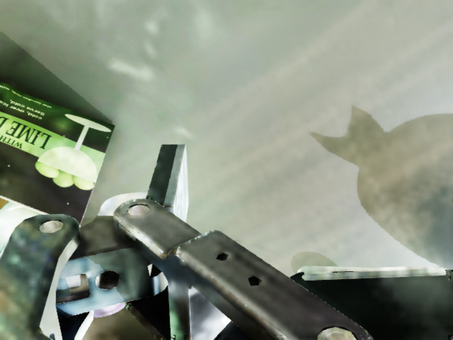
(1) what sideways move puts the gripper in line with point <73, 190>?
A. left: 124 mm
B. right: 124 mm
Solution: A. left: 124 mm
(2) Tell me whether point <209, 103> sits left of the fingers.
A. No
B. Yes
Solution: B. Yes
(3) What's the sideways correction so the jaws line up with point <263, 69> in mm?
Solution: Left: 6 mm.
(4) Depth reading at point <73, 190>?
A. 311 mm
B. 125 mm
C. 198 mm
Solution: A. 311 mm
(5) How big a vertical shift, in the gripper frame, aims the gripper at point <73, 190>?
A. up: 77 mm
B. down: 77 mm
Solution: B. down: 77 mm
